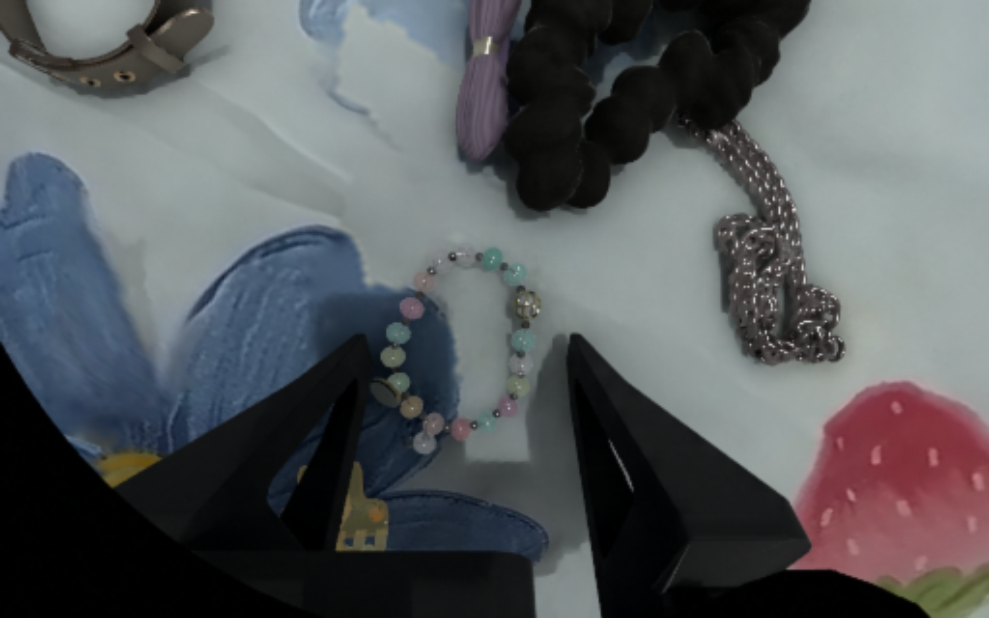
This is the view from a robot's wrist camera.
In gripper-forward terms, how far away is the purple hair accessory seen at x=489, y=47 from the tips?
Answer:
approx. 0.039m
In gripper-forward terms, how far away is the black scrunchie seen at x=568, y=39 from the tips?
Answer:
approx. 0.023m
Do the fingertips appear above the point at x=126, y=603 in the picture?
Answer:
yes
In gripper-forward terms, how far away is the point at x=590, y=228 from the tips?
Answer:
approx. 0.029m
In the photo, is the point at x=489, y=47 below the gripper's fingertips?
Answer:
no
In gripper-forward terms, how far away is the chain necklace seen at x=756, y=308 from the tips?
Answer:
approx. 0.011m
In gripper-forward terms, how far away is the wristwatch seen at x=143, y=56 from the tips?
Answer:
approx. 0.039m
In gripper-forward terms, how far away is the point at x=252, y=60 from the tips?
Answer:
approx. 0.055m
